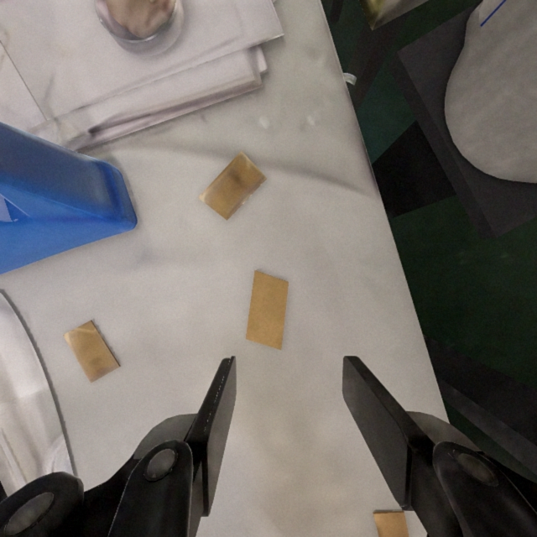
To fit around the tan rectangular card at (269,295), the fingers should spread 4 cm.
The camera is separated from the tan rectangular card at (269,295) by 18 cm.
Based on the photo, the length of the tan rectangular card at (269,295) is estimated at 8 cm.
